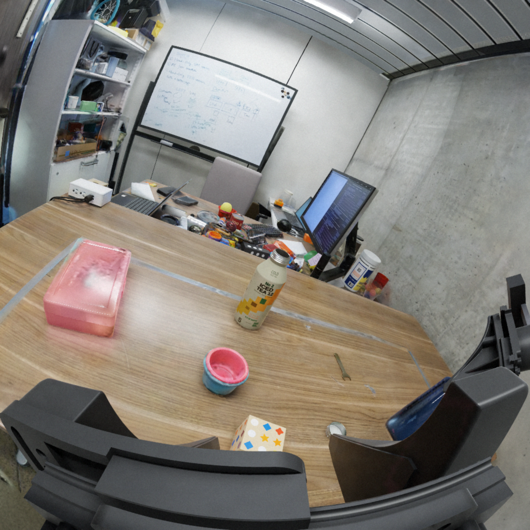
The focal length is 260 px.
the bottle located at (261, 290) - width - 64 mm.
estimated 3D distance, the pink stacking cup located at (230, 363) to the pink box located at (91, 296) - 257 mm.
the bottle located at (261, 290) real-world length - 183 mm.
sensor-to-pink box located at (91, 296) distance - 363 mm.
